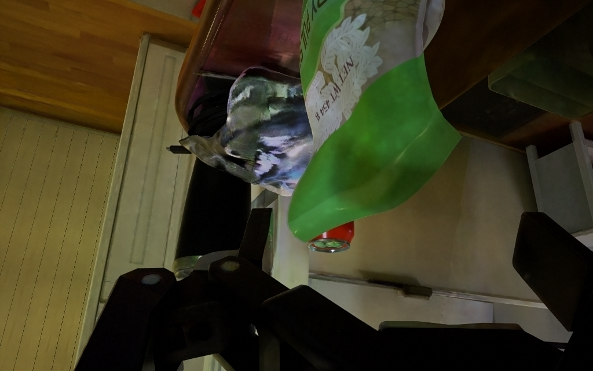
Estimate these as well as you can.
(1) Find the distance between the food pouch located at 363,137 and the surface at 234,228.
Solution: Approx. 0.363 m.
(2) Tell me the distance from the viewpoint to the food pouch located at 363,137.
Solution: Approx. 0.186 m.
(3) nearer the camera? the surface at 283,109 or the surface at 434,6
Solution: The surface at 434,6.
